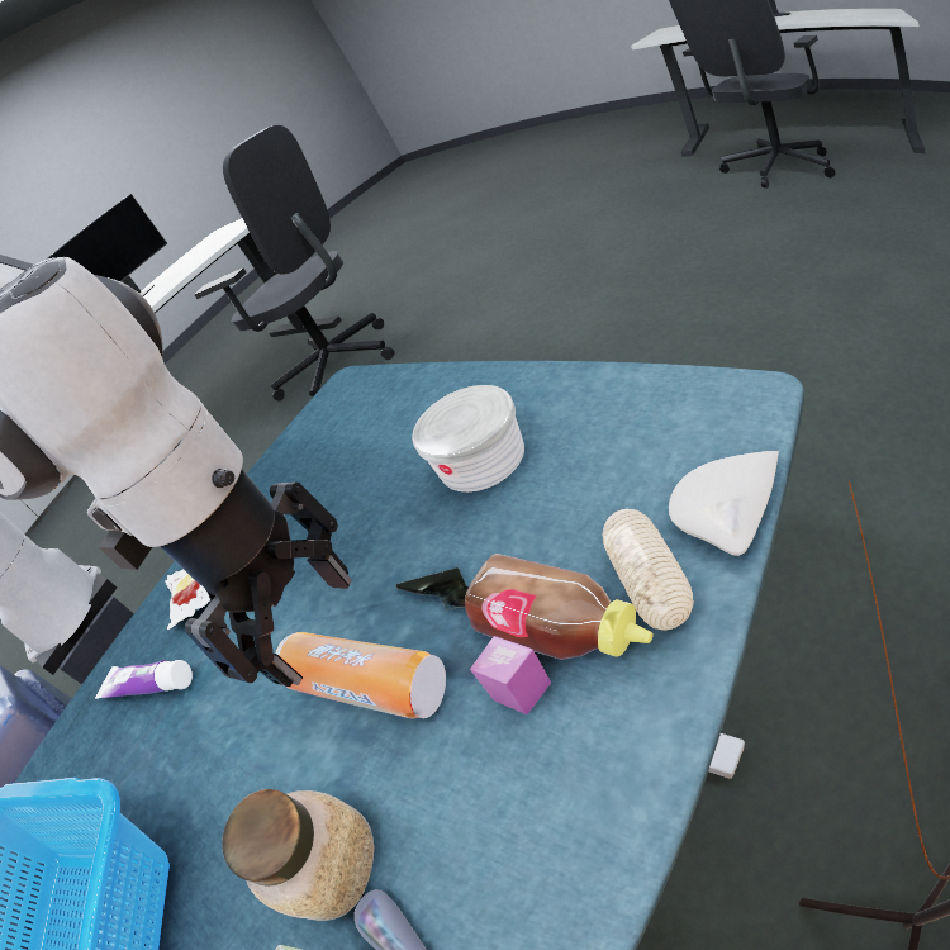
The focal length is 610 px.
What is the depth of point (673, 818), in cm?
33.5
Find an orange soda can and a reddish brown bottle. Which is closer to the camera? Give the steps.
Orange soda can: pixel (336, 660), depth ≈ 48.8 cm
Reddish brown bottle: pixel (563, 608), depth ≈ 42.3 cm
Depths: 42.3 < 48.8
Answer: reddish brown bottle
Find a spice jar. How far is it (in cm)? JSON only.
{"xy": [335, 829], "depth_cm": 38.3}
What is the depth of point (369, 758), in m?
0.476
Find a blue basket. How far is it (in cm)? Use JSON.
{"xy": [84, 832], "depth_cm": 49.7}
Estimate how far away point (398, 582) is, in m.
0.591
